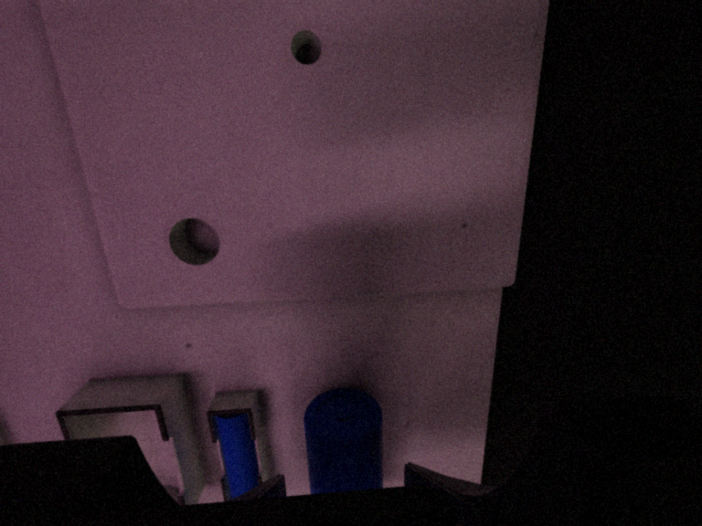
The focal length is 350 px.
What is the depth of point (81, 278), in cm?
13.7
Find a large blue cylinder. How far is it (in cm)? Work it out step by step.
Position in the image: (343, 464)
Endpoints: (306, 442), (382, 436)
Apparent span = sqrt((382 - 306)**2 + (442 - 436)**2) = 76 px
Actual span ~ 3.1 cm
Depth = focal length * actual span / apparent span = 350 * 3.1 / 76 = 14.3 cm
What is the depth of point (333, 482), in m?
0.14
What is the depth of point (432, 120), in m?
0.12
